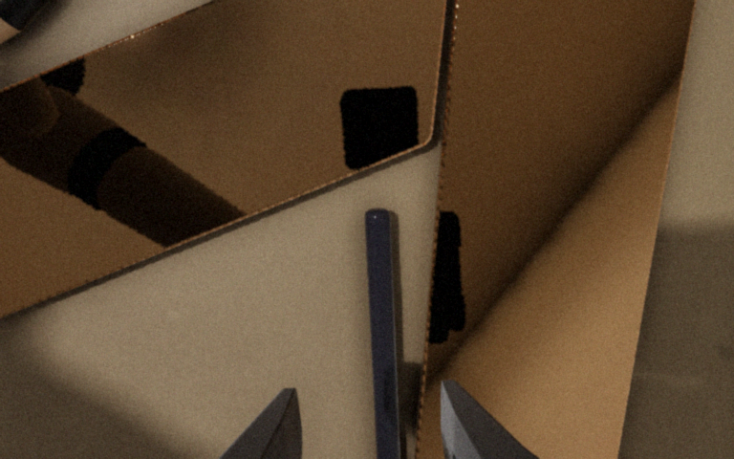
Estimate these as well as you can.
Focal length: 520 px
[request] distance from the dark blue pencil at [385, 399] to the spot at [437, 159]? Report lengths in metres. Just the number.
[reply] 0.072
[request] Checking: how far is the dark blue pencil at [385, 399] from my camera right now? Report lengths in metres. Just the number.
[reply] 0.154
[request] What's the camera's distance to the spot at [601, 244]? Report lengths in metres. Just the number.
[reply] 0.147
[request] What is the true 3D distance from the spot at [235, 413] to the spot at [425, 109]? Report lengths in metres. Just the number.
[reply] 0.108
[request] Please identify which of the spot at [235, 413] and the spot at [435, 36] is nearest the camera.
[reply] spot at [435, 36]
